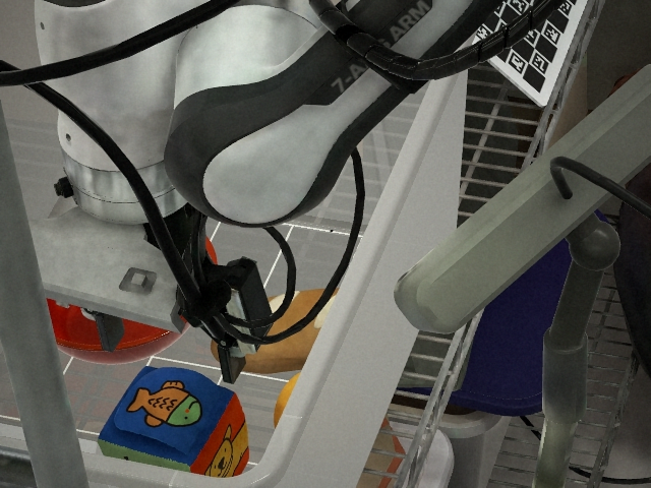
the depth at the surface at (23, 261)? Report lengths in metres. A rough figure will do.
1.2

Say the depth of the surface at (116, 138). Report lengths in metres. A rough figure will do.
1.6

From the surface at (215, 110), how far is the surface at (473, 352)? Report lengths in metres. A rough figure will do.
1.0

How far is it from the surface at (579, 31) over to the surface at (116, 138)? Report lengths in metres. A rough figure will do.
0.7

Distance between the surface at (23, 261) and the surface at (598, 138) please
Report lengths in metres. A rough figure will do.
0.3

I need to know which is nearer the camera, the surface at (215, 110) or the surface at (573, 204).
surface at (573, 204)

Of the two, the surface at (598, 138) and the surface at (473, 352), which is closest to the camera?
surface at (598, 138)

